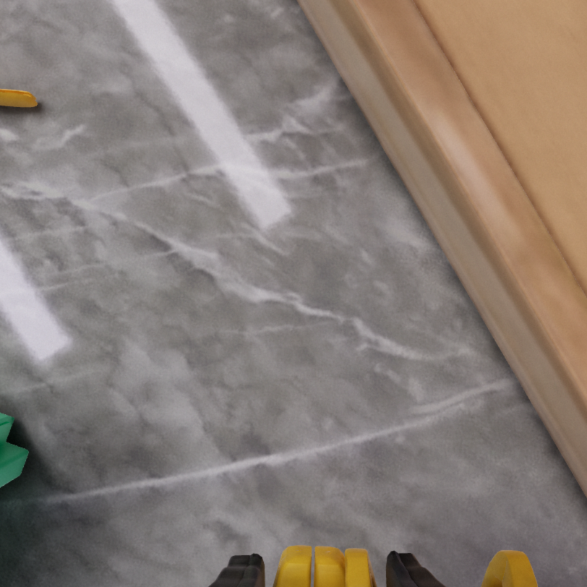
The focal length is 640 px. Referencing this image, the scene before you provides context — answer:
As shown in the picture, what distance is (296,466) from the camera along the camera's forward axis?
0.760 ft

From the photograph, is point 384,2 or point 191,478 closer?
point 384,2

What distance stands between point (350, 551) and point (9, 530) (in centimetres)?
17.1

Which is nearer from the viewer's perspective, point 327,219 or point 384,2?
point 384,2

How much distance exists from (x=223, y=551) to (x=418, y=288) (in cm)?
11.8

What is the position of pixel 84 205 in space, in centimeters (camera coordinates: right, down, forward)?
(-7.5, -3.2, 23.4)

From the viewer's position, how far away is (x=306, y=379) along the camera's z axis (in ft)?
0.764

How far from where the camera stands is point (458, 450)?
23.2cm

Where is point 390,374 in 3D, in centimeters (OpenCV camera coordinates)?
(3.5, 3.0, 23.3)

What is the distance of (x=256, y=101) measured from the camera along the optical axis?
23.6 cm

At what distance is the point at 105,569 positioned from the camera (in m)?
0.230

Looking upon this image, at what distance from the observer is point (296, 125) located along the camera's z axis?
0.236 m

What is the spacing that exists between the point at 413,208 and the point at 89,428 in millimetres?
142

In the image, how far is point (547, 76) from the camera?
0.754ft

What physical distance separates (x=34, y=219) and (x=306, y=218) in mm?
98

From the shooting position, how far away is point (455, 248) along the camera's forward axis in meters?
0.217
